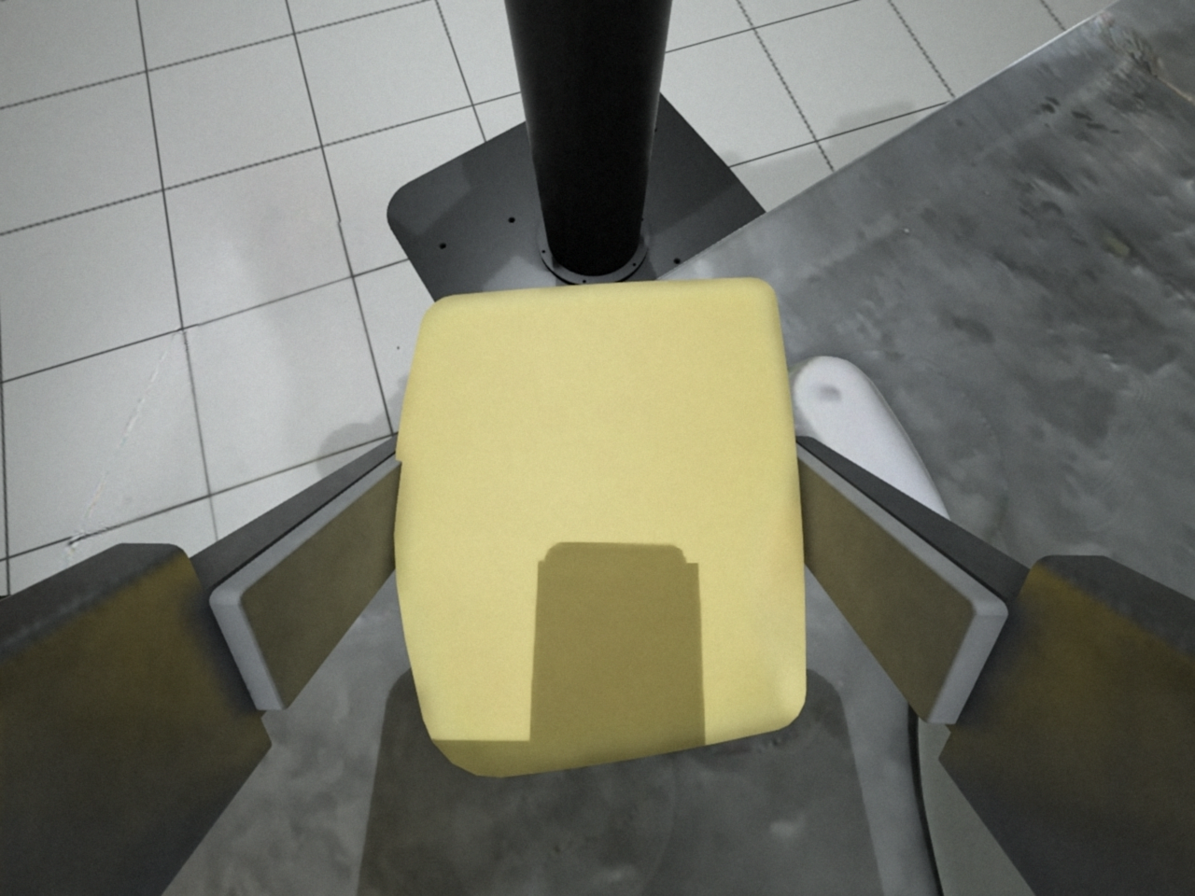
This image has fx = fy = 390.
I'd like to know the width of the yellow cheese block at [546, 527]. A rough figure will do. Write numbers in words. seven centimetres
What's the depth to the yellow cheese block at [546, 527]? A rough figure will do. Write numbers in words. seven centimetres
